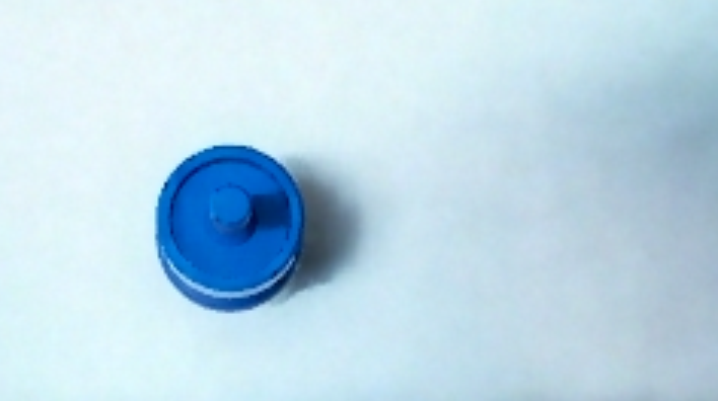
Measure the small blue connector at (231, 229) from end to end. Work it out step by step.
Physical size ~ 1.2 cm
Edge pixels: (155, 229), (303, 229)
Size in the image = 303 - 155 = 148 px
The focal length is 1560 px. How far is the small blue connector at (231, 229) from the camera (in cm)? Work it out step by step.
Depth = focal length * physical size / size in the image = 1560 * 1.2 / 148 = 12.6 cm
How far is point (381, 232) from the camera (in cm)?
14.6
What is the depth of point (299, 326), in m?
0.146
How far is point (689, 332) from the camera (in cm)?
14.6
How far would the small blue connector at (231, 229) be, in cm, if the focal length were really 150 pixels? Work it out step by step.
Depth = focal length * physical size / size in the image = 150 * 1.2 / 148 = 1.2 cm
